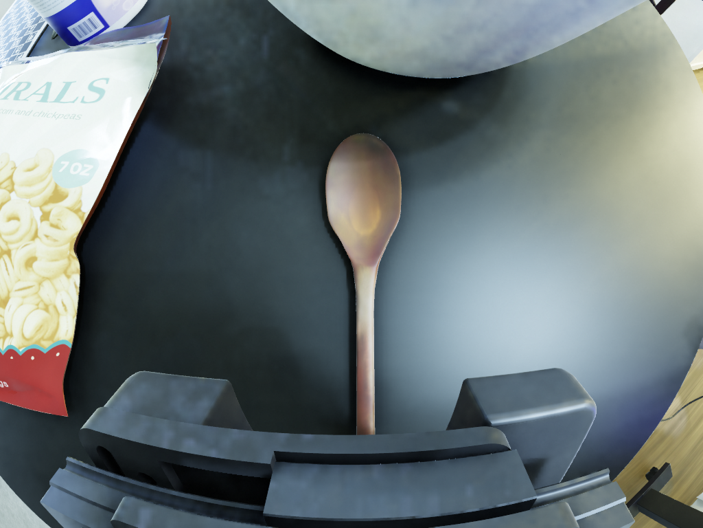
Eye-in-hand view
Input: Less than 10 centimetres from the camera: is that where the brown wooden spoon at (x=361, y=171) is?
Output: No.
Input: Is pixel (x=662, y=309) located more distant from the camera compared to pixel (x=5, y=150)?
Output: Yes.
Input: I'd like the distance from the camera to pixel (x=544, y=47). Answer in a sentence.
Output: I'd say 12.1 centimetres.
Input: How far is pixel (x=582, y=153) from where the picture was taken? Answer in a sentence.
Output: Its depth is about 18.4 centimetres.
